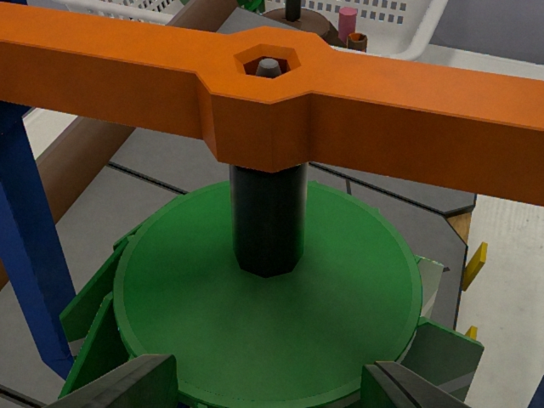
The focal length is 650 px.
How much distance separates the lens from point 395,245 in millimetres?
151

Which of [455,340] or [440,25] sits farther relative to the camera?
[440,25]

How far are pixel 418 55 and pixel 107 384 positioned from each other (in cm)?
45.6

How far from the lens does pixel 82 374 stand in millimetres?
142

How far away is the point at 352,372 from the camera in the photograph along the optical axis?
125mm

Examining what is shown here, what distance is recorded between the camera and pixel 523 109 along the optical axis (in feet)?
0.314

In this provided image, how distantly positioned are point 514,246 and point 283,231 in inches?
16.21

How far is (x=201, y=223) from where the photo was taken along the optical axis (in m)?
0.151

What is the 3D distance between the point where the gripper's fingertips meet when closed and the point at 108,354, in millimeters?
51

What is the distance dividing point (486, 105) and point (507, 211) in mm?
456

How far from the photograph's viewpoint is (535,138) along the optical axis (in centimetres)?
9.3

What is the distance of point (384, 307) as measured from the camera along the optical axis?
5.35 inches

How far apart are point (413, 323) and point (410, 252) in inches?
0.80

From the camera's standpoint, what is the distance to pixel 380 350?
0.129 meters

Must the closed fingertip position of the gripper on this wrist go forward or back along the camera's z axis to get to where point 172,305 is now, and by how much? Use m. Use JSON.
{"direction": "forward", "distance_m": 0.022}

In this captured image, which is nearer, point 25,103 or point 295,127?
point 295,127

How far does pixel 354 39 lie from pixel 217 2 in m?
0.273

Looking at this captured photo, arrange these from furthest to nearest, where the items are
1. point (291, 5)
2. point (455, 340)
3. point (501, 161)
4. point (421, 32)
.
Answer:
point (291, 5) > point (421, 32) > point (455, 340) > point (501, 161)

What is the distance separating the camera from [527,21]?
73.9 centimetres

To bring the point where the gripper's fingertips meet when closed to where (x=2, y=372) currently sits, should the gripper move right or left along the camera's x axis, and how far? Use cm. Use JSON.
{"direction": "left", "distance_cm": 9.7}

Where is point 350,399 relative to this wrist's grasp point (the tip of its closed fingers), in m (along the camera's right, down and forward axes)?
(0.017, 0.011, 0.012)

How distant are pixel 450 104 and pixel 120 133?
0.260m

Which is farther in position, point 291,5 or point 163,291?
point 291,5

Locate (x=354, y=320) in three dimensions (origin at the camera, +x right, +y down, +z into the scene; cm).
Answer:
(1.7, 2.4, 13.2)

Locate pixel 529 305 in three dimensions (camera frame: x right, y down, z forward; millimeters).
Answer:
(179, 71, 453)

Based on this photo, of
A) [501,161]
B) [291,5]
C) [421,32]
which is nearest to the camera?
[501,161]

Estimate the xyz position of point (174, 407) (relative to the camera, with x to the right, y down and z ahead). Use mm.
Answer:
(-17, 36, 116)
